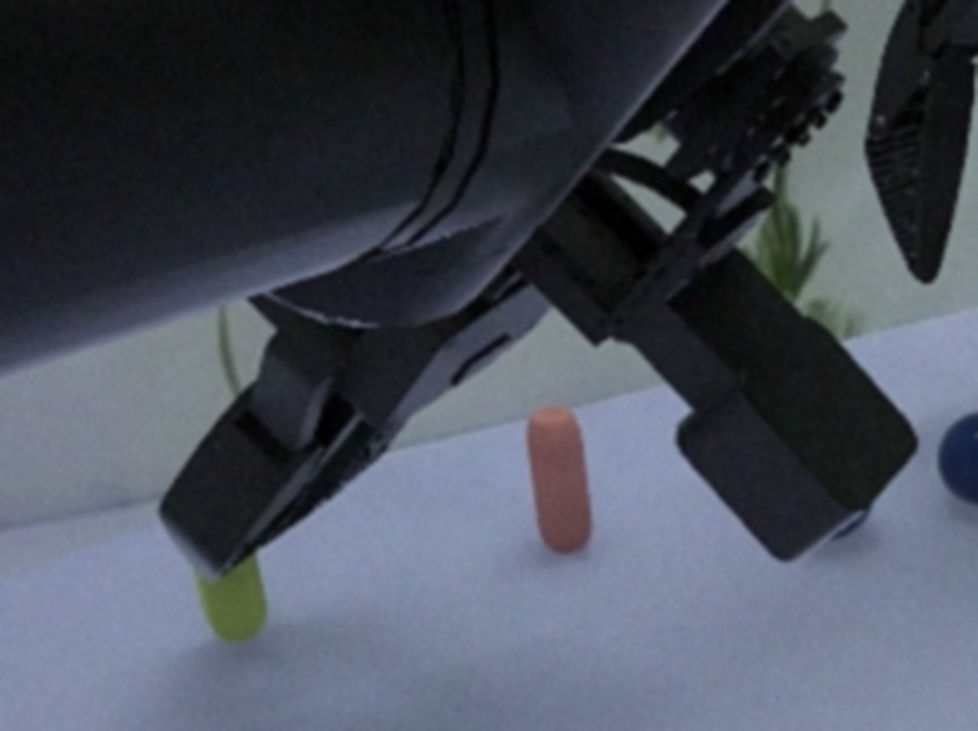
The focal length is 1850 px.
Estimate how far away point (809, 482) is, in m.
0.447
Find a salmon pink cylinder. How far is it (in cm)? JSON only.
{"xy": [549, 438], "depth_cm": 63.2}
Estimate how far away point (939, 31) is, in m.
0.636
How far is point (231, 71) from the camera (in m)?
0.247
